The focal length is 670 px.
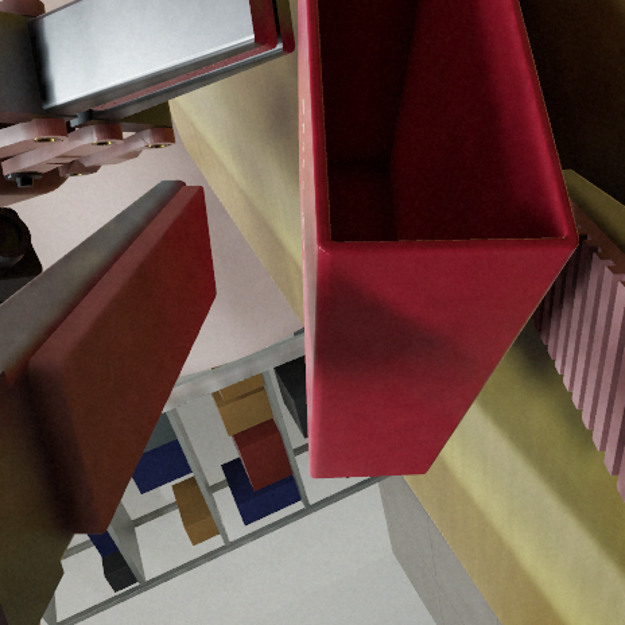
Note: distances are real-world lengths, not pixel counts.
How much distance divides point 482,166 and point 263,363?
0.722m

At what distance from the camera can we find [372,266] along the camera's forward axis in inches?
2.47

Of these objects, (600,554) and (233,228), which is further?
(233,228)

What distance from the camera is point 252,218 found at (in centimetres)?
40.8

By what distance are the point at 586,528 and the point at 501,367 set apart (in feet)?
0.134

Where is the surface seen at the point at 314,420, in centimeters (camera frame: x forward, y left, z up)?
(10.4, 0.0, -1.7)

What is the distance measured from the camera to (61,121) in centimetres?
16.2

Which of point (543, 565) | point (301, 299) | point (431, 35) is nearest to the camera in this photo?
point (431, 35)

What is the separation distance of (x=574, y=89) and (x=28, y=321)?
8.4cm

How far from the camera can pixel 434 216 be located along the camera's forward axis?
0.391 ft

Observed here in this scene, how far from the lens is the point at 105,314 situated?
66mm

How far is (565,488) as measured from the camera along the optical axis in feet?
0.499

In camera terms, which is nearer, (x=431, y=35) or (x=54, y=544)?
(x=54, y=544)

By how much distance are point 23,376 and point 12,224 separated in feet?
0.531

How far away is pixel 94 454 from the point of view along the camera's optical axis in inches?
2.48

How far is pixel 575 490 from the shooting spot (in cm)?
14.8

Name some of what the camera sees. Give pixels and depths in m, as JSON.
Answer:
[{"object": "red box lid", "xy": [442, 38], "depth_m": 0.110}]

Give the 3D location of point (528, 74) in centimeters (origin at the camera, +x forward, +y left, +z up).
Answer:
(7.1, -2.3, 2.5)
